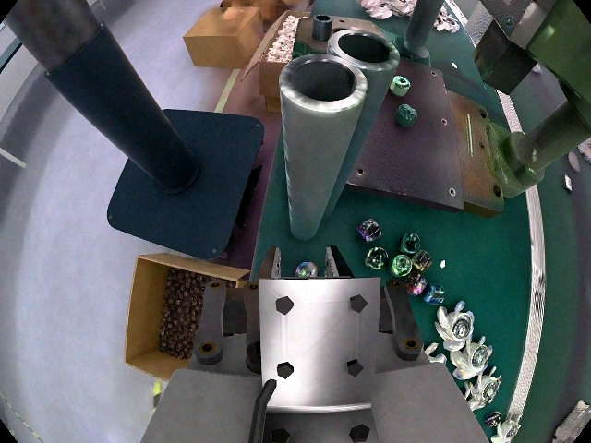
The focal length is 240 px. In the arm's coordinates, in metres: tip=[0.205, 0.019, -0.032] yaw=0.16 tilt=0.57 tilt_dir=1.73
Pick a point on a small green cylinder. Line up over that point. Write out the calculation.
Small green cylinder: at (406, 111)
Where the gripper would land: (302, 263)
Gap right in the image ≈ 0.098 m
Gap up in the image ≈ 0.131 m
Image right, in the arm's axes = (cos(yaw), sin(yaw)) = (cos(0.16), sin(0.16)) = (0.987, 0.159)
Image up, in the arm's axes = (-sin(yaw), cos(yaw)) = (-0.159, 0.987)
Move = gap right × image right + gap up × image up = 0.098 × (0.987, 0.159) + 0.131 × (-0.159, 0.987) = (0.076, 0.145) m
New position = tip + move = (0.205, 0.019) + (0.076, 0.145) = (0.281, 0.164) m
Length of the move = √(0.076² + 0.145²) = 0.164 m
Lined up to begin with (within 0.02 m)? 0.164 ≥ 0.02, so no
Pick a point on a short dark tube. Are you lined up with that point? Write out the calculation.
Short dark tube: at (318, 23)
Where the gripper would land: (302, 263)
Gap right in the image ≈ 0.024 m
Gap up in the image ≈ 0.273 m
Image right, in the arm's axes = (cos(yaw), sin(yaw)) = (cos(0.16), sin(0.16)) = (0.987, 0.159)
Image up, in the arm's axes = (-sin(yaw), cos(yaw)) = (-0.159, 0.987)
Move = gap right × image right + gap up × image up = 0.024 × (0.987, 0.159) + 0.273 × (-0.159, 0.987) = (-0.020, 0.273) m
New position = tip + move = (0.205, 0.019) + (-0.020, 0.273) = (0.185, 0.292) m
Length of the move = √((-0.020)² + 0.273²) = 0.274 m
Lined up (within 0.02 m)? 0.274 ≥ 0.02, so no
